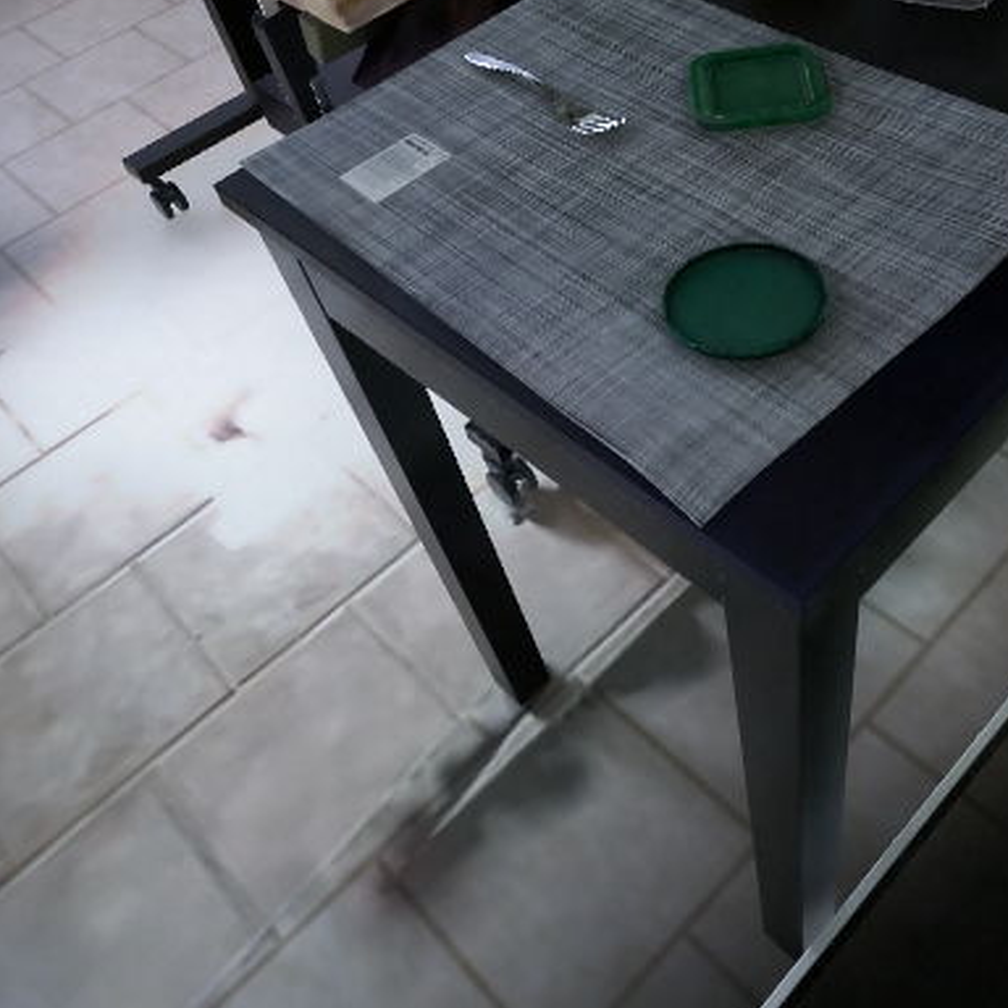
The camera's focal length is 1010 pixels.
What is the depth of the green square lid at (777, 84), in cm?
64.1
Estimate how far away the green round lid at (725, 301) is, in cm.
53.2
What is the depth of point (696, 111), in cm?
64.2
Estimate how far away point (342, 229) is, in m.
0.624
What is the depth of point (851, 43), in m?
0.684
